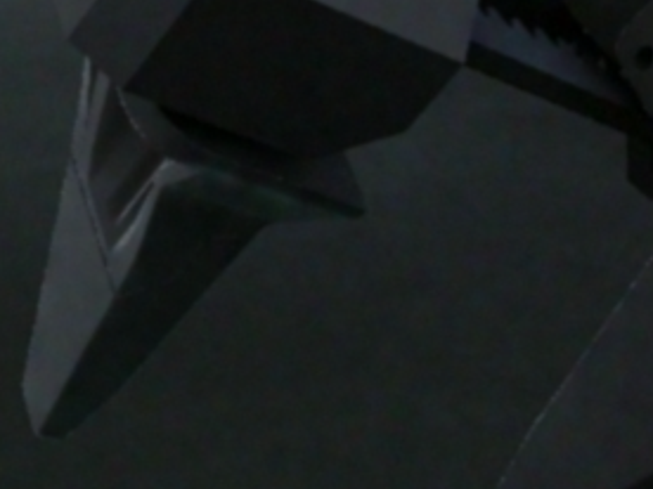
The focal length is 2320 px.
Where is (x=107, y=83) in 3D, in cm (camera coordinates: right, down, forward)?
(-2.8, -2.1, 29.9)

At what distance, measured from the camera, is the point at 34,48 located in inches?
39.41

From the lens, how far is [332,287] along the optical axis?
0.782 meters

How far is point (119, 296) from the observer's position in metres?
0.292

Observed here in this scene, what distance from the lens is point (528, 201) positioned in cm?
84.0

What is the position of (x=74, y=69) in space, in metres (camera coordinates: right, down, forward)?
(-0.106, -0.074, 0.976)

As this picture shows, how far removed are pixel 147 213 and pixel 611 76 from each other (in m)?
0.059

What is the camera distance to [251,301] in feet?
2.539

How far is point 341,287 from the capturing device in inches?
30.77

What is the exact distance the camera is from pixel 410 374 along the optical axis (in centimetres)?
72.5

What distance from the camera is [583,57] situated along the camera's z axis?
287 millimetres

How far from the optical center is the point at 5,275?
0.797m

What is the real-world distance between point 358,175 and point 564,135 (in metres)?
0.085

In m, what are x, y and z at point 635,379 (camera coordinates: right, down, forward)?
(0.048, 0.021, 0.361)
